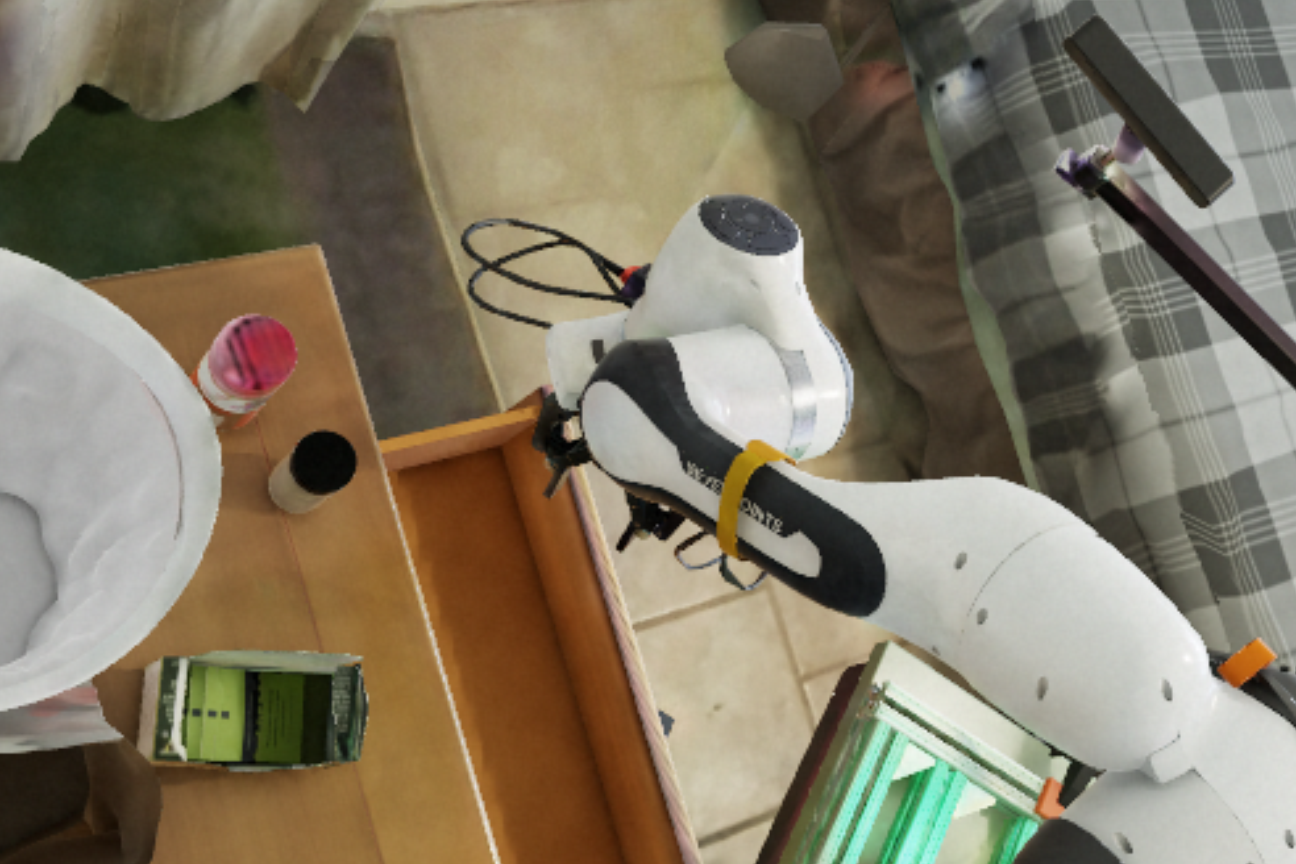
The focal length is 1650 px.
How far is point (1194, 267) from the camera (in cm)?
142.2
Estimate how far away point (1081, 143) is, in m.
2.08
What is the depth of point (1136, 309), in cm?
207.9
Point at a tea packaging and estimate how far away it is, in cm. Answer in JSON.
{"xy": [285, 723], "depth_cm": 118.7}
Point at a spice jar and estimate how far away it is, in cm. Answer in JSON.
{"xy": [280, 491], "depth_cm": 120.9}
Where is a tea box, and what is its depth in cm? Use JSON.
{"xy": [330, 741], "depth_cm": 119.7}
